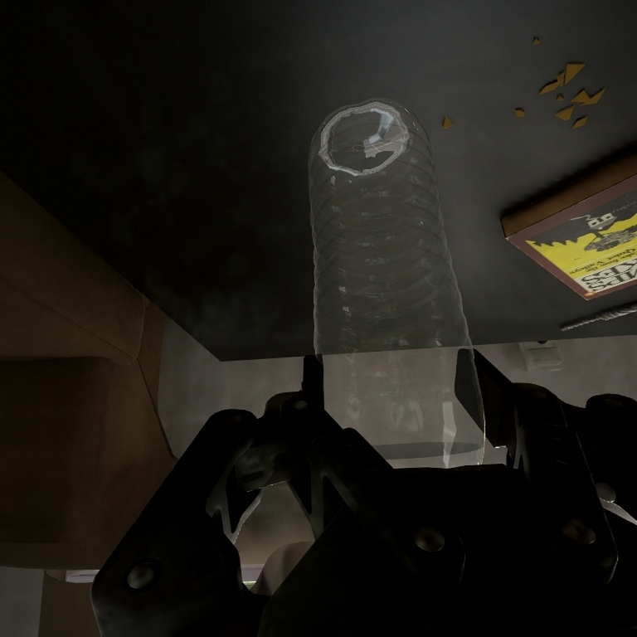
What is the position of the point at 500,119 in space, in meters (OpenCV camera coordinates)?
(0.106, -0.116, 0.234)

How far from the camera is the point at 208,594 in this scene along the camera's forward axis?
6.6 centimetres

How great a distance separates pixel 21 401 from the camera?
1.813 ft

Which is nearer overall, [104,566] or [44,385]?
[104,566]

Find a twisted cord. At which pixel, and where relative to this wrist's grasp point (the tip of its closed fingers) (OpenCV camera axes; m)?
(629, 307), offset (0.342, -0.035, 0.311)

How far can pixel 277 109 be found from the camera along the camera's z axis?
223 millimetres

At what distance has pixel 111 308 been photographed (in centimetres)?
55.7

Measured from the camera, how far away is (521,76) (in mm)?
211

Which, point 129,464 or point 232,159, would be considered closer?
point 232,159

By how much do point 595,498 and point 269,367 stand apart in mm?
957

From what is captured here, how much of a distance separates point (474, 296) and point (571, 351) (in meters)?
0.66

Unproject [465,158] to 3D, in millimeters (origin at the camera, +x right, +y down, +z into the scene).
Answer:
(95, -103, 261)

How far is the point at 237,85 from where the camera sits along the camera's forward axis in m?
0.21

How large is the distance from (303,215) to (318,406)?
216mm

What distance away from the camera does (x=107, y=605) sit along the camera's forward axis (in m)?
0.06

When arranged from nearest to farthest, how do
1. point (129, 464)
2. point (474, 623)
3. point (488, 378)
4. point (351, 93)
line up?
point (474, 623)
point (488, 378)
point (351, 93)
point (129, 464)

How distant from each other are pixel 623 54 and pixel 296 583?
0.891ft

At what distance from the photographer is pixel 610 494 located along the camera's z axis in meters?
0.11
